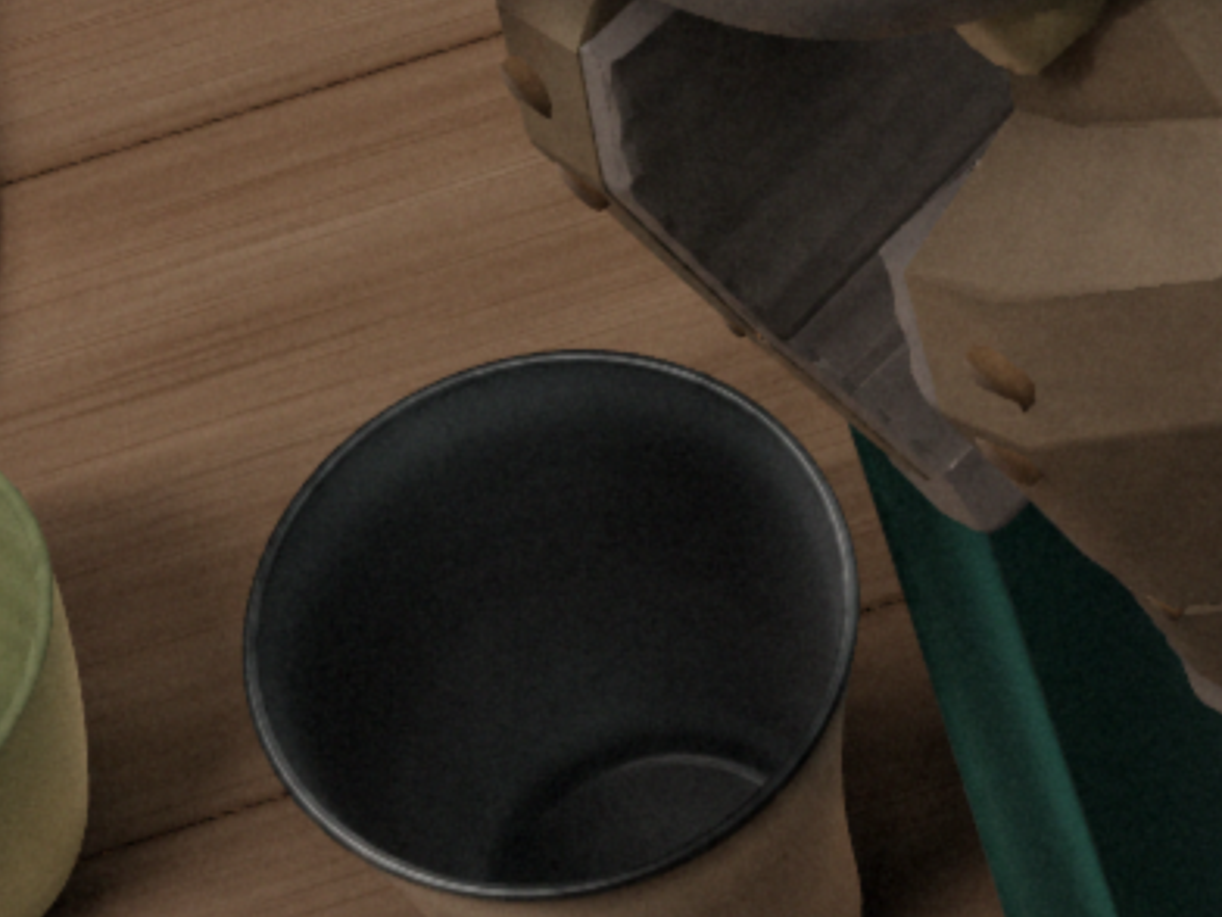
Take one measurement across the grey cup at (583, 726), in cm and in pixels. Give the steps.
True span ≈ 7.4 cm
Endpoints: (252, 726), (844, 726)
Apparent span = 844 - 252 = 592 px
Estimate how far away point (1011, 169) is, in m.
0.21
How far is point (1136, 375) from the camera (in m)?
0.21
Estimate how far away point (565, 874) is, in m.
0.43
